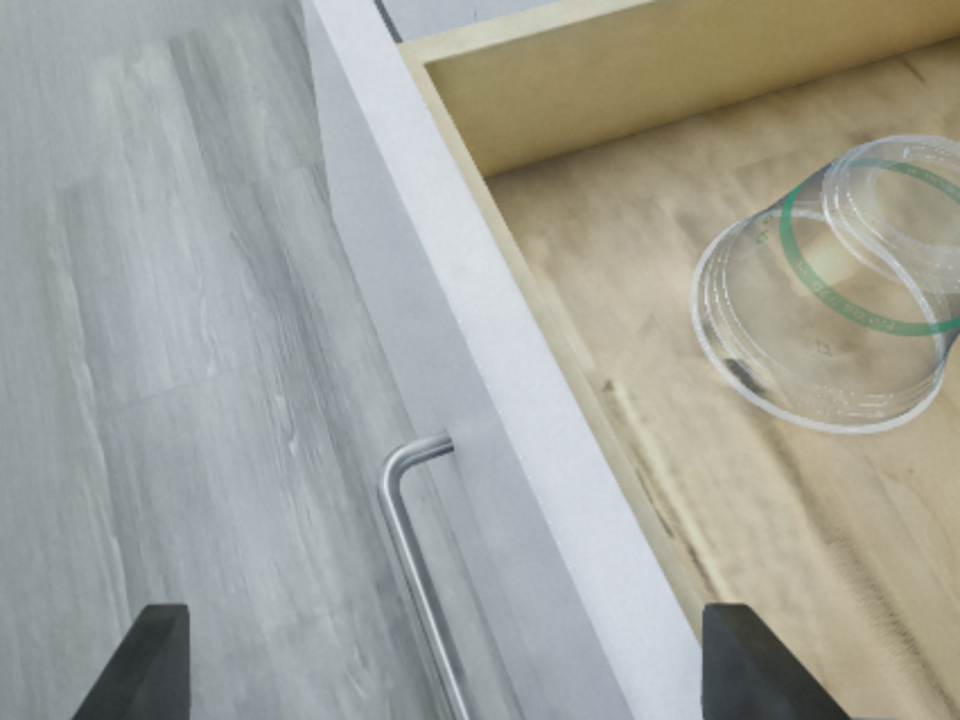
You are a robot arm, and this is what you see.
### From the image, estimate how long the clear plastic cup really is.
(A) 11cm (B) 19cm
A

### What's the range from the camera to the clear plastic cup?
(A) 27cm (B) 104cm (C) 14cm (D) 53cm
A

